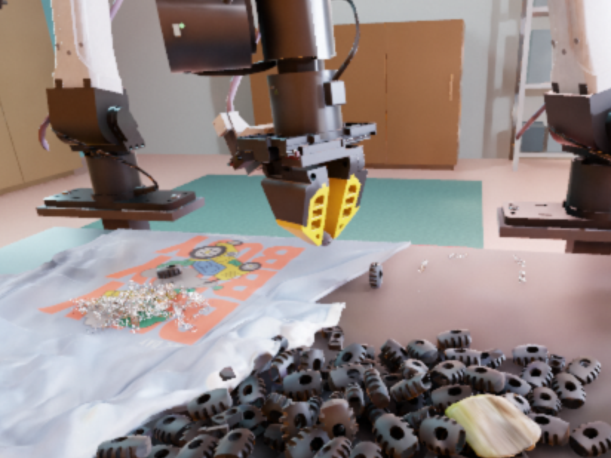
Could you check if the dark grey housing at pixel 288,366 is closer to the camera than 60 centimetres?
Yes.
what is distance of the point at 343,94 to the camera
About 37.7 centimetres.
Range to the point at 109,433?
About 24.3 centimetres.
Compare the point at 209,249 with the point at 297,446: which one is closer to the camera?
The point at 297,446.
is the point at 463,226 behind the point at 410,363 depth-wise
Yes.
